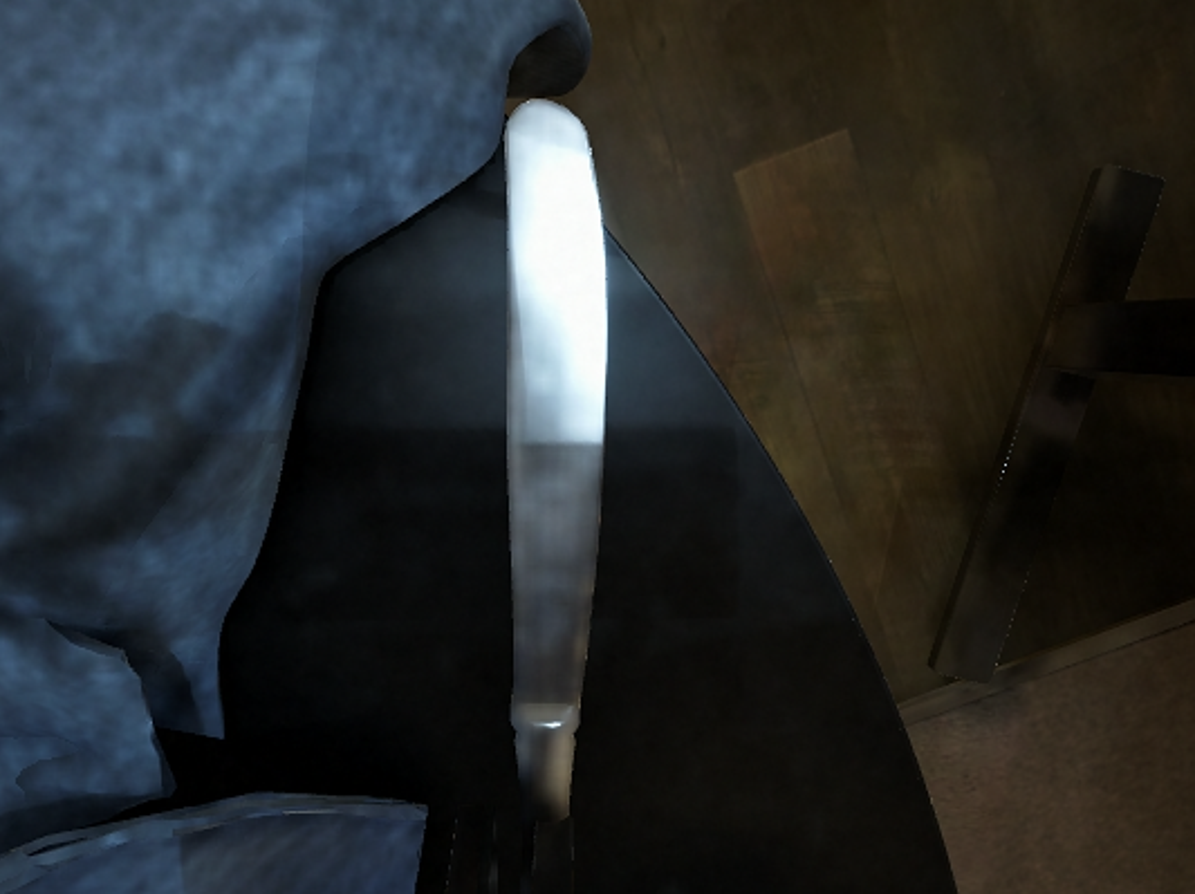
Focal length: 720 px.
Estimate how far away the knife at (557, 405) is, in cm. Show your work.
Actual size ≈ 12.4 cm
Endpoints: (555, 103), (560, 819)
Apparent size = √((560 - 555)² + (819 - 103)²) = 716 px
Distance from the camera = focal length · actual size / apparent size = 720 · 12.4 / 716 = 12.5 cm
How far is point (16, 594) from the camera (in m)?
0.147
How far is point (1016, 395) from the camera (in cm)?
92.6
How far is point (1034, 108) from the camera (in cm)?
87.3
